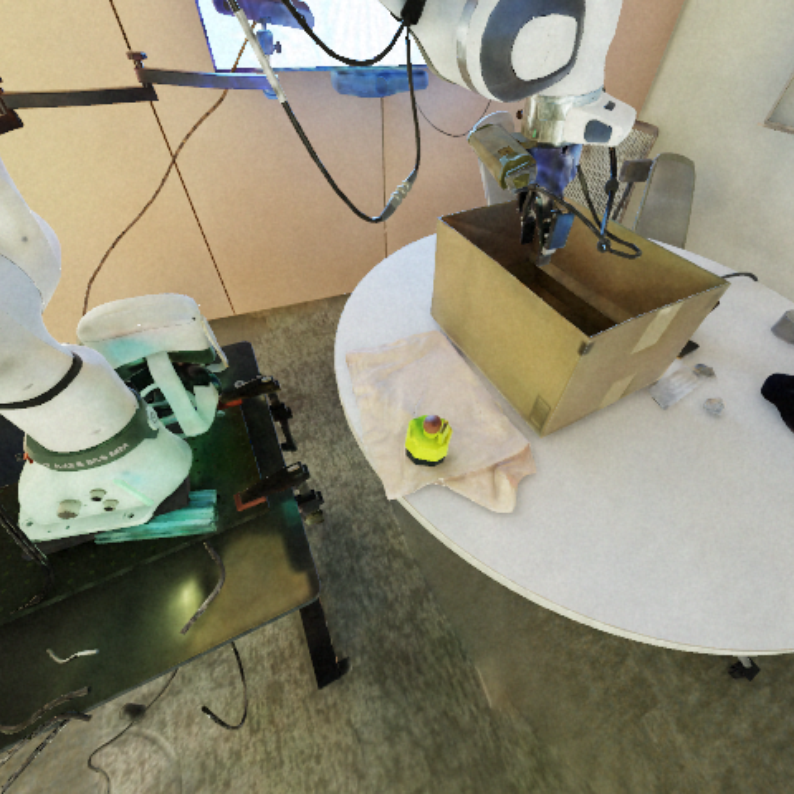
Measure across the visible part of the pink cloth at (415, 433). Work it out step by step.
Real span ≈ 28.7 cm
Endpoints: (364, 446), (502, 413)
Span in pixels = √((502 − 364)² + (446 − 413)²) = 142 px
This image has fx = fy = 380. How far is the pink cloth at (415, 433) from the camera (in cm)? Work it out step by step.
Distance = focal length × real span ÷ span in pixels = 380 × 28.7 ÷ 142 = 76.8 cm
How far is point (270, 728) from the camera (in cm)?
98.2
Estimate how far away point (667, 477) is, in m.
0.717
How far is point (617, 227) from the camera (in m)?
0.830
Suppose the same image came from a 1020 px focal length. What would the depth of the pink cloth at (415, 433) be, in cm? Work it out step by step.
Distance = focal length × real span ÷ span in pixels = 1020 × 28.7 ÷ 142 = 206.2 cm
